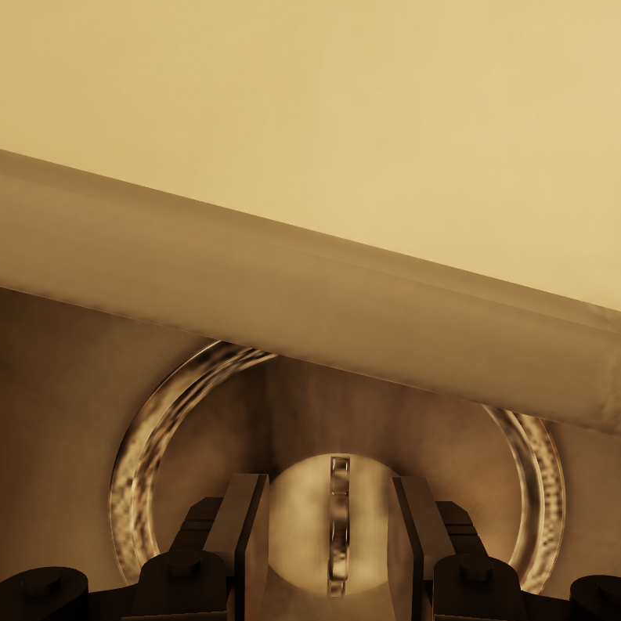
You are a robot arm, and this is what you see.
is the point at (344, 22) closer than 4.9 inches to the camera -> Yes.
Checking: how far is the point at (203, 254) from the point at (344, 22)? Give it in inches. -> The 3D distance between the point at (203, 254) and the point at (344, 22) comes to 1.1 inches.
Tell which is farther away: the point at (250, 124) or the point at (72, 566). -> Measured from the camera, the farther of the point at (250, 124) and the point at (72, 566) is the point at (72, 566).
How far is the point at (606, 319) from me, looking through this camera? Give it in inches. -> The picture puts the point at (606, 319) at a depth of 3.3 inches.
If you stretched a string from the point at (252, 346) straight to the point at (250, 124), how long would it be? Give it in inches. -> The direct distance between the point at (252, 346) and the point at (250, 124) works out to 0.9 inches.
